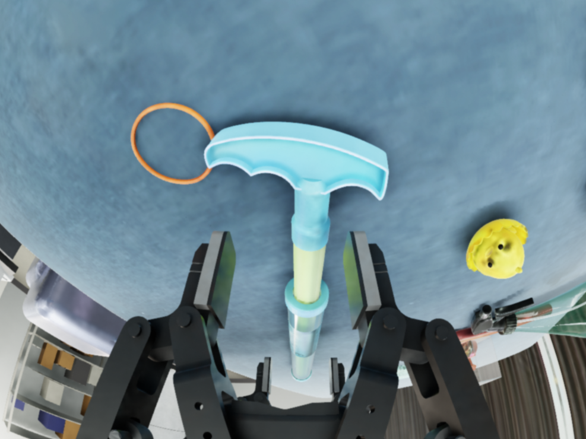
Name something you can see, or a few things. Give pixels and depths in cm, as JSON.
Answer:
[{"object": "orange rubber band", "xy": [132, 139], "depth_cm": 11.2}]

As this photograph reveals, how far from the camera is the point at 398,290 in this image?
0.211m

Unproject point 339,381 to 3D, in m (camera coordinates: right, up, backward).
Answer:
(0.045, -0.159, -0.232)

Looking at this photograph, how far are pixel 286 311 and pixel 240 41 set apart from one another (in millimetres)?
215

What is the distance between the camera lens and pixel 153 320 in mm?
86

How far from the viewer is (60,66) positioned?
0.080m

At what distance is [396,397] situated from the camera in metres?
1.147

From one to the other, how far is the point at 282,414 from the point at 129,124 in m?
0.133

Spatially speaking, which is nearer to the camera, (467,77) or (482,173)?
(467,77)

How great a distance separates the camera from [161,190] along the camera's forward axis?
0.137m

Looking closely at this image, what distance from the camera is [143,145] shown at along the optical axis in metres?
0.117

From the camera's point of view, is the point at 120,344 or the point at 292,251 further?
the point at 292,251

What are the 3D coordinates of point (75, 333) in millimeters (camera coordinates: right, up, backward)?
(-370, -194, -328)

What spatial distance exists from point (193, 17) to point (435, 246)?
0.188 metres

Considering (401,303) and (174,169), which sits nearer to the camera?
(174,169)

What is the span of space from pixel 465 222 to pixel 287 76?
13.8cm

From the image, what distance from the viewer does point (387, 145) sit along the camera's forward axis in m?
0.115

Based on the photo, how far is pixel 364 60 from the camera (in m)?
0.088
